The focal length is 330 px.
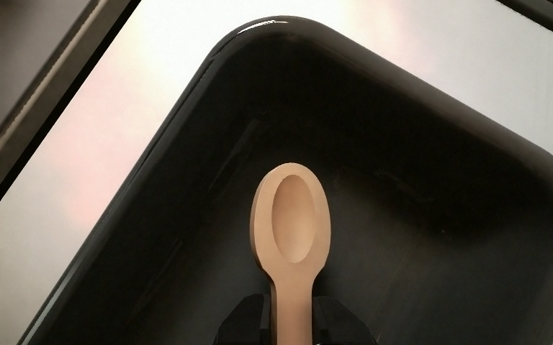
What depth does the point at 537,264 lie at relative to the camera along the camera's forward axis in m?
0.14

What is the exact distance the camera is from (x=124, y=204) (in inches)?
5.16

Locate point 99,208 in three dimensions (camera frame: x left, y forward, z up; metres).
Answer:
(0.073, 0.136, -0.015)

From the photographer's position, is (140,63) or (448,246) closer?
(140,63)

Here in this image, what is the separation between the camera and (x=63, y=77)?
278mm

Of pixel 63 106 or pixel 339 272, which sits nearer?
pixel 339 272

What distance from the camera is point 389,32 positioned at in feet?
0.48

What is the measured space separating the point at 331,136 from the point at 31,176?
0.15 m

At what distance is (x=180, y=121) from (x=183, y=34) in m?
0.04

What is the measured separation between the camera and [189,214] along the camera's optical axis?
18.8cm

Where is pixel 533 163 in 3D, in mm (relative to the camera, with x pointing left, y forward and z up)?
(-105, 135, 4)

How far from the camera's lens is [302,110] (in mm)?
188

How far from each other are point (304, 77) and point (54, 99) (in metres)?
0.24

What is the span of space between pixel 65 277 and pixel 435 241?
184 mm

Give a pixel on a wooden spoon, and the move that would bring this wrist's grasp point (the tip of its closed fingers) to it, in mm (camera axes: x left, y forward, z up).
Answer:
[281,237], offset (4, -3, 37)

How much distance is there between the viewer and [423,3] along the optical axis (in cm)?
14.7

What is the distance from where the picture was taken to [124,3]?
29.5 centimetres

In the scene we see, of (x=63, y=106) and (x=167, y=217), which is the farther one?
(x=63, y=106)
